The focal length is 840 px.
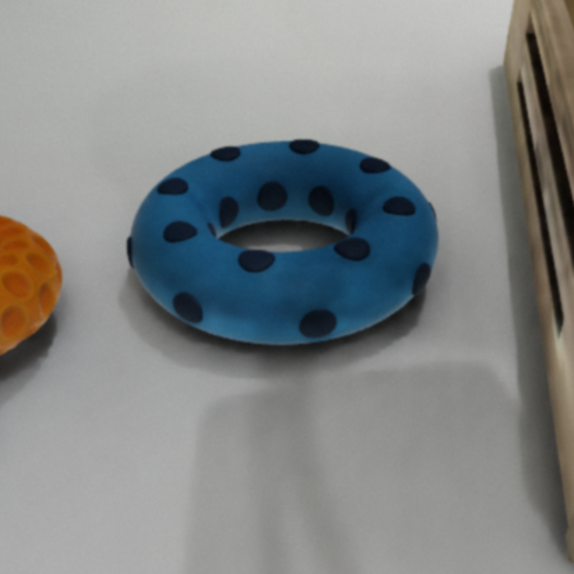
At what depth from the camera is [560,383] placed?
214 millimetres

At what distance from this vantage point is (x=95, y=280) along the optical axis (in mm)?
278

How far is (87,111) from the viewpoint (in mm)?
388

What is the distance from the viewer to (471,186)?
32.6cm

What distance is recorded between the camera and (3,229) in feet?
0.835

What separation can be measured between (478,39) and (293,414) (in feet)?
0.962

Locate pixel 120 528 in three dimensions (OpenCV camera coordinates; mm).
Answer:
(-39, 57, 191)

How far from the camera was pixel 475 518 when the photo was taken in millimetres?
193

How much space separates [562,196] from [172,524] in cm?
14.4

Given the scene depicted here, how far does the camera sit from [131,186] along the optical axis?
1.083 ft

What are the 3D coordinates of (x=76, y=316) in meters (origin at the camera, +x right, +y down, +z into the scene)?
(-0.066, 0.010, 0.261)

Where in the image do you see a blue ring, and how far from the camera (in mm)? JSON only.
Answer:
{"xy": [307, 306], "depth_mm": 231}

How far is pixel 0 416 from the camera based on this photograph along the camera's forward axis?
22.4 centimetres
